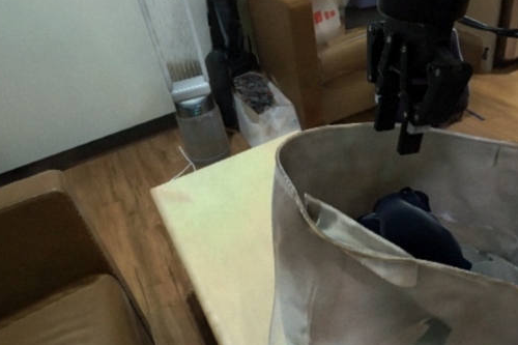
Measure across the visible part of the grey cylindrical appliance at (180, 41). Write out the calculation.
Real size ≈ 19.2 cm
Edge pixels: (154, 50), (197, 36)
Size in pixels = √((197 - 154)² + (50 - 36)²) = 45 px
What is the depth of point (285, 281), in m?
0.579
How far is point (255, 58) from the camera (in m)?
2.309
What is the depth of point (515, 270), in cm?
56.7
